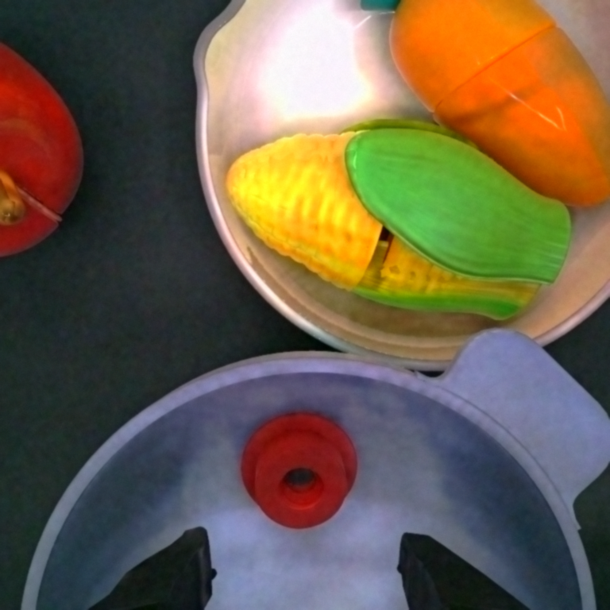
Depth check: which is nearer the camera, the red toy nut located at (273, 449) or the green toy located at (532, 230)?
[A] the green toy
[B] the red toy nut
[A]
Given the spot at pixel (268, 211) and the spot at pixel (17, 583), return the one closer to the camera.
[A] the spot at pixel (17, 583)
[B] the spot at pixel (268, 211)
[B]
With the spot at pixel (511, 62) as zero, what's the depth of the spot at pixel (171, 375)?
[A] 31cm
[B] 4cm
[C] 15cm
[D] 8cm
[B]
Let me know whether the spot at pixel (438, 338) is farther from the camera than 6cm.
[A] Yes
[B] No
[A]
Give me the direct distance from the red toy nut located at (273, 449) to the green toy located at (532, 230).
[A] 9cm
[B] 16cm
[A]
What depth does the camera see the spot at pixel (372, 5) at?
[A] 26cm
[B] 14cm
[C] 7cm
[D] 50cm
[B]
